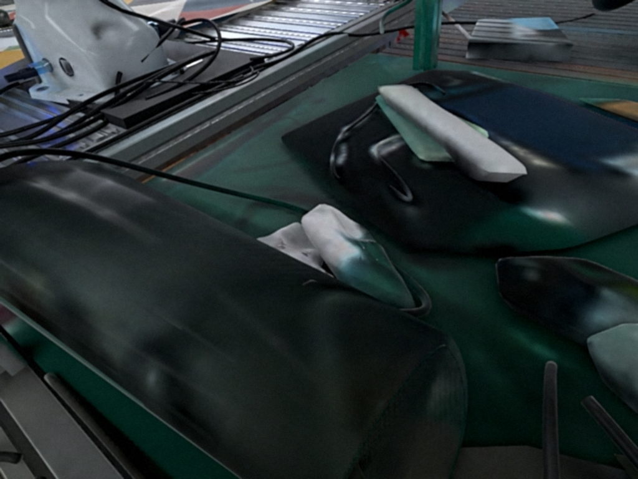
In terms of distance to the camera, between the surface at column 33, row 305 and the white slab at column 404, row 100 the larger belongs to the white slab at column 404, row 100.
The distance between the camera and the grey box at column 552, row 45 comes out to 61.6 cm.
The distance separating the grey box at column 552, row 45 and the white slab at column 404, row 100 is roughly 32.9 cm.
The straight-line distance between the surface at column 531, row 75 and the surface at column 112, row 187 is 57.9 cm.
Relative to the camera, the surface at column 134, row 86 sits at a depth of 48.8 cm.
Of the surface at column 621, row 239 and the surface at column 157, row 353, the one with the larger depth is the surface at column 621, row 239.
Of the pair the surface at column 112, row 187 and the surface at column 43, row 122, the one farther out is the surface at column 43, row 122.
